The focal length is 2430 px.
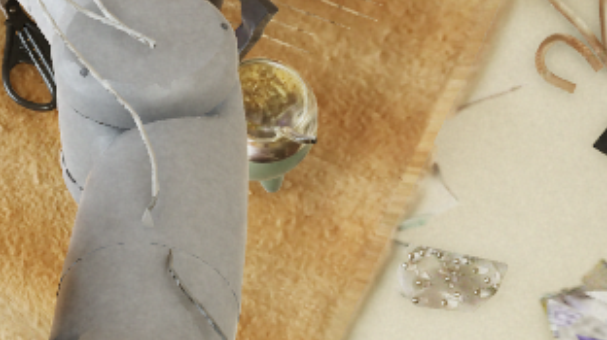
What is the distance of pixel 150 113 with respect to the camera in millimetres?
1285

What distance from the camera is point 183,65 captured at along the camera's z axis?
1291 mm

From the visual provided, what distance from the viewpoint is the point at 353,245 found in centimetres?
175.2

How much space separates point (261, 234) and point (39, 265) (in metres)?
0.160

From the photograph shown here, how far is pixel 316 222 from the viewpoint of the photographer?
1.758 metres

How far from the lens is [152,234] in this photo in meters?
1.209

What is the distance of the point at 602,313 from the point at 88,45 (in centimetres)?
58.6

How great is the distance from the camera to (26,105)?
5.797ft

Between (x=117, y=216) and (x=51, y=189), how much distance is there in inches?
21.03

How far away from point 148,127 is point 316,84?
0.541 m

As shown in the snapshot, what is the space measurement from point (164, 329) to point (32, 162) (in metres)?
0.612

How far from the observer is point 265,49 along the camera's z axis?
1.816 meters

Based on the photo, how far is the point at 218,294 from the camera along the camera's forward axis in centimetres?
120.7

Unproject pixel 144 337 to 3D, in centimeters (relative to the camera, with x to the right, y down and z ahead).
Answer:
(-7.5, 7.9, 115.6)

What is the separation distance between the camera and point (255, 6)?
1.650m

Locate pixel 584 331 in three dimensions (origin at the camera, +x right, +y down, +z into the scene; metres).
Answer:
(0.201, 0.116, 1.752)

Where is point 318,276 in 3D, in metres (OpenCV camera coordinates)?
(0.010, 0.076, 1.740)
